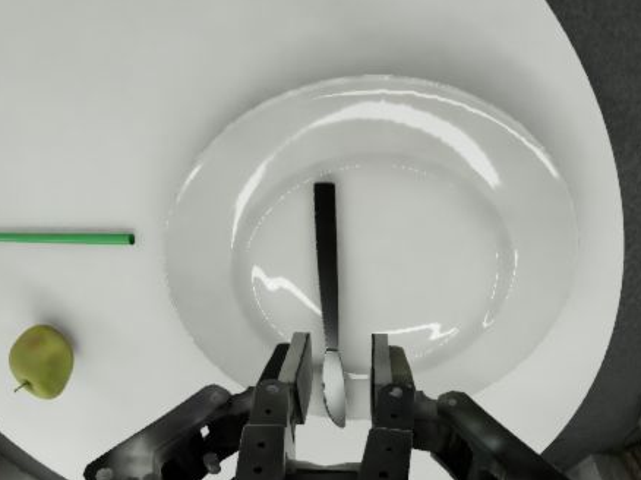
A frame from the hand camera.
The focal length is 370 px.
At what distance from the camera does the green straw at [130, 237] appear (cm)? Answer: Approximately 23 cm.
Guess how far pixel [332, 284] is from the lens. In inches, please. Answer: 8 in or so.
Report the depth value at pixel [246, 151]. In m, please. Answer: I'd say 0.17 m.
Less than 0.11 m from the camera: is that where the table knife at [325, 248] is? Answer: no
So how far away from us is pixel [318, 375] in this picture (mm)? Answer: It's roughly 264 mm from the lens.
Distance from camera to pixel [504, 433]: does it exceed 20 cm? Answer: no
